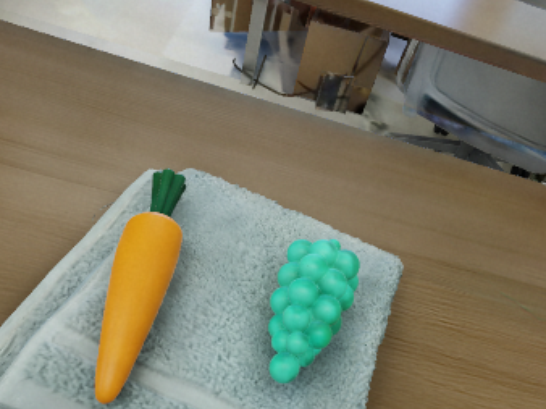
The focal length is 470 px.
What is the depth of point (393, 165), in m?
0.423
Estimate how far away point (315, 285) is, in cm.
23.3
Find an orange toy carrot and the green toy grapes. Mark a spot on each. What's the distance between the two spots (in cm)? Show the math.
Orange toy carrot: at (152, 241), depth ≈ 23.2 cm
Green toy grapes: at (312, 285), depth ≈ 23.0 cm
Gap in the image plane ≈ 8.2 cm
Depth gap = 23.2 − 23.0 = 0.2 cm
Straight-line distance = √(gap in the image plane² + depth gap²) = √(8.2² + 0.2²) = 8.2 cm
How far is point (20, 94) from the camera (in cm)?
35.2
